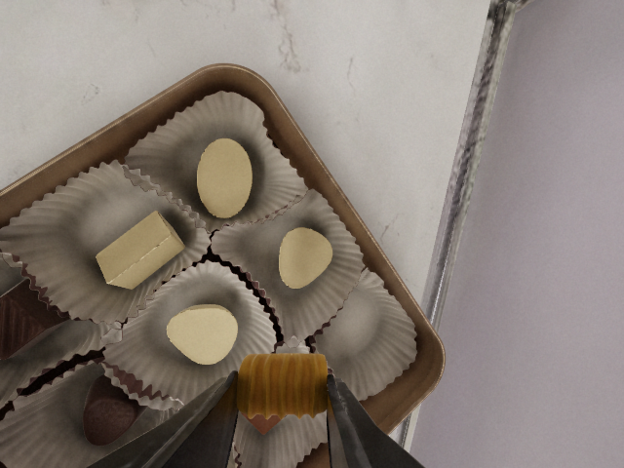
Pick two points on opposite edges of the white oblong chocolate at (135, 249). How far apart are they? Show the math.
Real span ~ 2.4 cm
Edges: (123, 234), (153, 272)
Span in pixels = sqrt((153 - 123)**2 + (272 - 234)**2) = 48 px
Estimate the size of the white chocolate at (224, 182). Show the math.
Real span ~ 4.1 cm
Edges: (224, 138), (224, 218)
Span in pixels = 218 - 138 = 80 px
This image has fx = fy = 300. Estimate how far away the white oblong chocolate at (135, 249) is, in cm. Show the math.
Depth = focal length * real span / span in pixels = 300 * 2.4 / 48 = 15.0 cm
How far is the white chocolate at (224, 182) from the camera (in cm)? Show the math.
Depth = focal length * real span / span in pixels = 300 * 4.1 / 80 = 15.4 cm
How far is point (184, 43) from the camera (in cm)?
16.2
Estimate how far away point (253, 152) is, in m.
0.175
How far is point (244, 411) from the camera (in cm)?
10.1
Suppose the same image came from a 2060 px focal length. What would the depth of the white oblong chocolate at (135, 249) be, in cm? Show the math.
Depth = focal length * real span / span in pixels = 2060 * 2.4 / 48 = 103.0 cm
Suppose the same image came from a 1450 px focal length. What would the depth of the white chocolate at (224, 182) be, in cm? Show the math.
Depth = focal length * real span / span in pixels = 1450 * 4.1 / 80 = 74.3 cm
